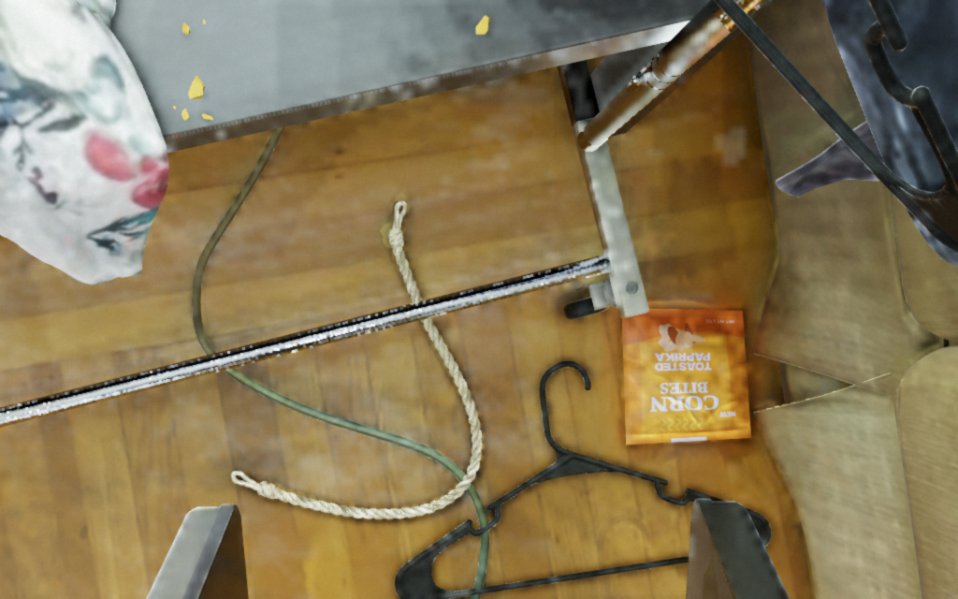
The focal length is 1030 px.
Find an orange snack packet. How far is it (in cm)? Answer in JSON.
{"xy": [692, 403], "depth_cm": 111.2}
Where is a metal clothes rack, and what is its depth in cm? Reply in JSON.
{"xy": [645, 89], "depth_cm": 78.2}
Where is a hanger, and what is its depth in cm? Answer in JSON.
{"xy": [418, 571], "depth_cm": 110.2}
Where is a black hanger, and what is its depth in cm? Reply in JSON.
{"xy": [944, 215], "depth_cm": 48.8}
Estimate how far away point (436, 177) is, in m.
1.12
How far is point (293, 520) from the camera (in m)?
1.10
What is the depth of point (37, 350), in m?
1.08
